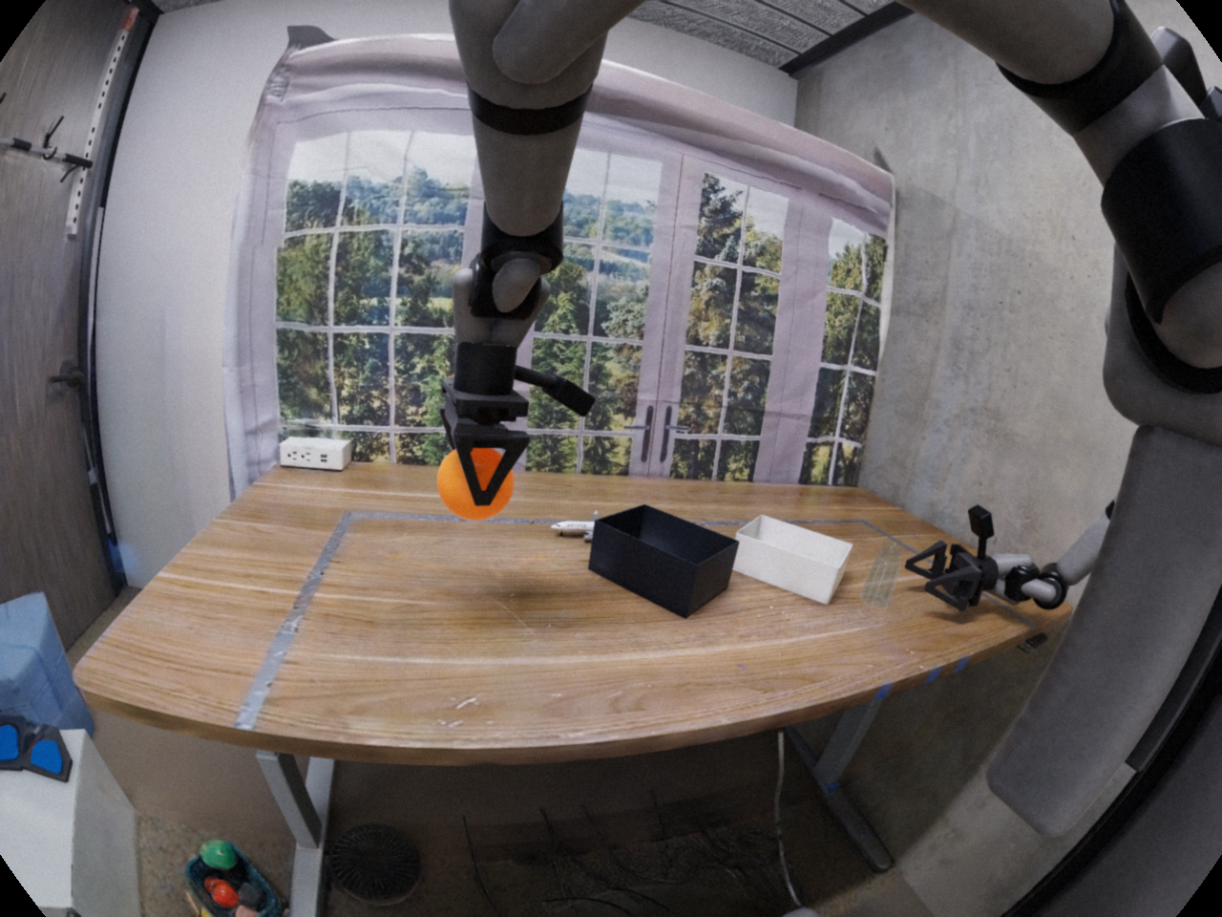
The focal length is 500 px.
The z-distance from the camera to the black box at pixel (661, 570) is 60 centimetres.
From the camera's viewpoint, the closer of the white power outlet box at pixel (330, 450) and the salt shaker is the salt shaker.
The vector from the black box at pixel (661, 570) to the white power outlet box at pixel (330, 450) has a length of 67 centimetres.
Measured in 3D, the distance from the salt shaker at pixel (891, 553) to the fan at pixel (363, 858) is 120 centimetres.
